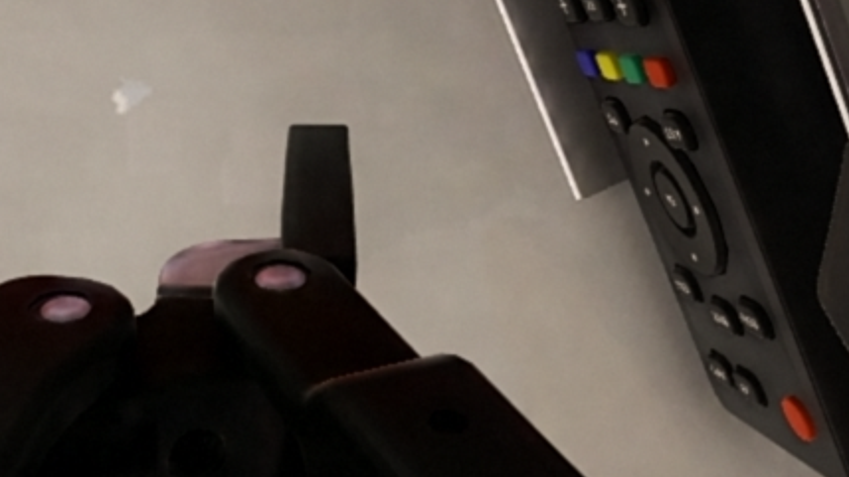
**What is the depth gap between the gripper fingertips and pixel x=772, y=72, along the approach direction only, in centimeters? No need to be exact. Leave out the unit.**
4

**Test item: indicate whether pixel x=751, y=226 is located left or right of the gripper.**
right

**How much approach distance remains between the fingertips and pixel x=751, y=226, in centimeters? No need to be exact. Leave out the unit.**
3

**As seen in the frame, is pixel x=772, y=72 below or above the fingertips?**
Above

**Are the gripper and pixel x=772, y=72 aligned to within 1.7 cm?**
No

